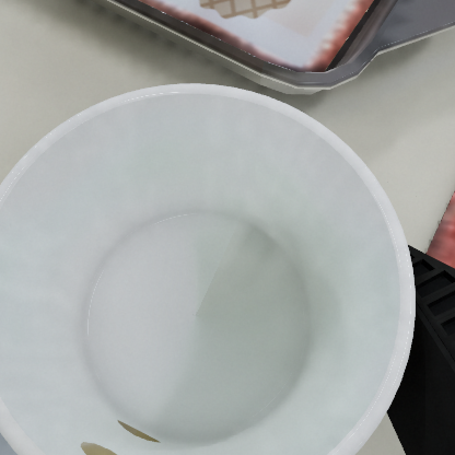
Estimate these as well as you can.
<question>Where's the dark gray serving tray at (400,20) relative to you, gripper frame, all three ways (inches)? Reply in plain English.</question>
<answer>The dark gray serving tray at (400,20) is 3.1 in to the right, 2.0 in up and 3.5 in forward.</answer>
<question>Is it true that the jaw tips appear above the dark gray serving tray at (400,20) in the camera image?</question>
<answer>No.</answer>
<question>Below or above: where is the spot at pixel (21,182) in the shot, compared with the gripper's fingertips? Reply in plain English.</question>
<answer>In the shot, the spot at pixel (21,182) is above the gripper's fingertips.</answer>
